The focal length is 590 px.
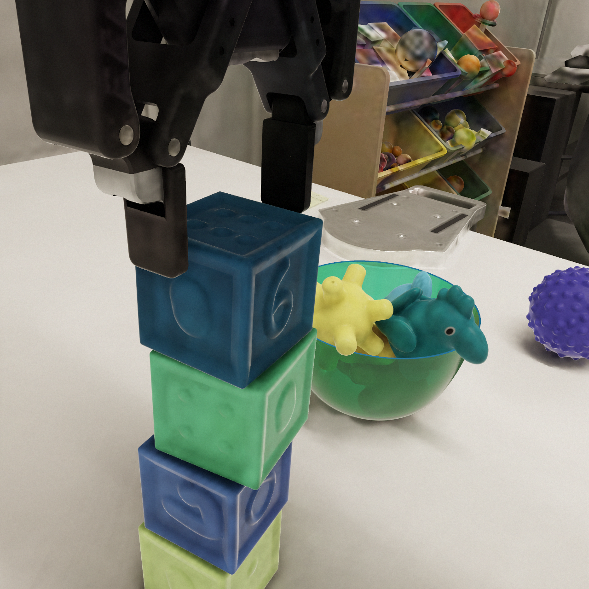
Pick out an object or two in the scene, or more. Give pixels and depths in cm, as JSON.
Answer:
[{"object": "dark blue toy block", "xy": [270, 293], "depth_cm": 21.9}, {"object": "grey metal plate", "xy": [360, 227], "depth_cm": 75.7}]

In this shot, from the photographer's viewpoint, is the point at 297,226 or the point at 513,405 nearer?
the point at 297,226

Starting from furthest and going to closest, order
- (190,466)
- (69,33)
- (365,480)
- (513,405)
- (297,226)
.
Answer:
(513,405), (365,480), (190,466), (297,226), (69,33)

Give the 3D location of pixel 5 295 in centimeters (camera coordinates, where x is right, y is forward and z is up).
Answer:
(-29.4, 59.5, -0.1)

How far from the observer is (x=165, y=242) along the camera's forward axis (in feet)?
0.60

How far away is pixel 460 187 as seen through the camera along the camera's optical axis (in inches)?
74.87

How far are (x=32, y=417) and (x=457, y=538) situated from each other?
0.31 m

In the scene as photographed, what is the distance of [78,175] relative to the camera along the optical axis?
0.95 metres

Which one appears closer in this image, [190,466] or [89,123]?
[89,123]

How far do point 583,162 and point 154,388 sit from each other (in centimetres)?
166.4

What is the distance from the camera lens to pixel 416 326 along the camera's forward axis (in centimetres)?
39.6

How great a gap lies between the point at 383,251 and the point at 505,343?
0.622 ft

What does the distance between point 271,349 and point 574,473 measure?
297mm

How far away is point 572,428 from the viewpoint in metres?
0.46

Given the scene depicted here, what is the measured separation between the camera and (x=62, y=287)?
617 millimetres

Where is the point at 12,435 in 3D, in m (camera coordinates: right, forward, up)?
(-0.203, 0.421, -0.101)

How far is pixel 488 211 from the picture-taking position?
2.03 m

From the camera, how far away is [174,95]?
0.16 meters
